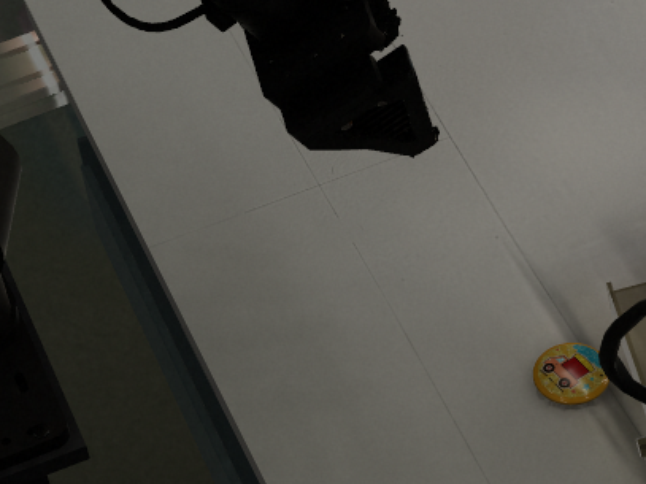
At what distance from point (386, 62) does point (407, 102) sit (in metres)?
0.024

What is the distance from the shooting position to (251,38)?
123.3cm

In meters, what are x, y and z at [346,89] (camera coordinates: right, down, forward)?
(0.011, -0.073, 1.207)

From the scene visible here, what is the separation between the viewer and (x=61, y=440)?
137.0cm

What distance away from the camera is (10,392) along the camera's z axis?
4.558 ft

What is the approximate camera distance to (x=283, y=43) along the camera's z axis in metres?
1.216

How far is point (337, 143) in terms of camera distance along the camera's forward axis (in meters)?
1.229

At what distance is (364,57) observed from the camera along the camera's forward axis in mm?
1199

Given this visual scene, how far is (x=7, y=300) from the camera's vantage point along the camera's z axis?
1.410m

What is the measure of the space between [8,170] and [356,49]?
24.2 centimetres

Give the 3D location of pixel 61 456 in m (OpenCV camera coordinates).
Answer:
(-0.143, 0.117, 1.370)

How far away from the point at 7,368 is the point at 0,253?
0.105 m

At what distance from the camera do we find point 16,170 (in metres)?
1.352

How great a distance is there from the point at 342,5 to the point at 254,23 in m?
0.043

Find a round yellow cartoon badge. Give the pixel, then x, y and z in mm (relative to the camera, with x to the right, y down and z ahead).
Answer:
(584, 373), at (145, 73, 1382)
